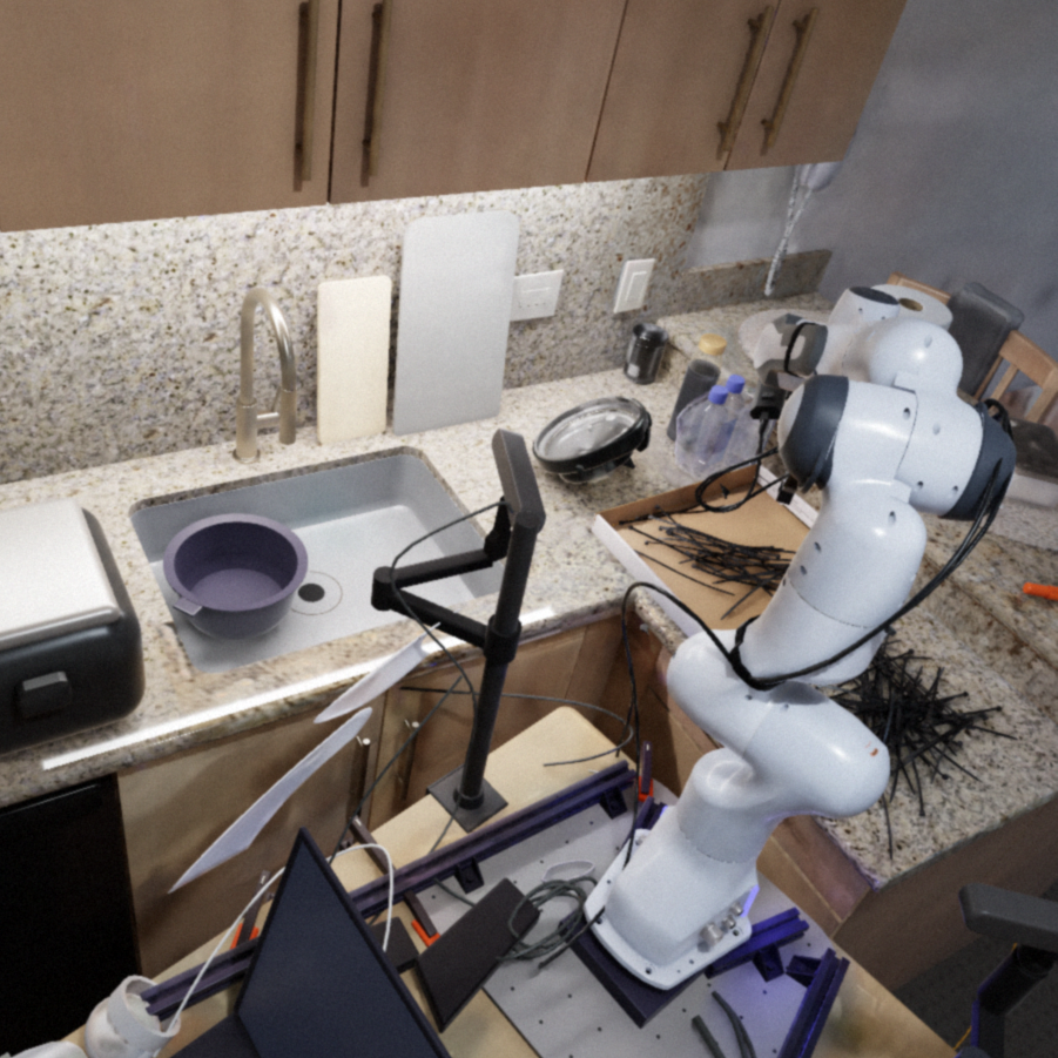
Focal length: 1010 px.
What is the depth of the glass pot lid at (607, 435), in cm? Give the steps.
True size ≈ 22.2 cm
Endpoints: (536, 461), (651, 420)
Size in pixels = √((651 - 536)² + (461 - 420)²) = 122 px
Depth = focal length × true size / size in pixels = 1010 × 22.2 / 122 = 183.8 cm
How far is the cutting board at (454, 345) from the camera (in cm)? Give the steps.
True size ≈ 40.9 cm
Endpoints: (450, 426), (462, 213)
Size in pixels = √((462 - 450)² + (426 - 213)²) = 213 px
Depth = focal length × true size / size in pixels = 1010 × 40.9 / 213 = 193.9 cm
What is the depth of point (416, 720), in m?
1.658
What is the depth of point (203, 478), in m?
1.771
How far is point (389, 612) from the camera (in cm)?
178.7
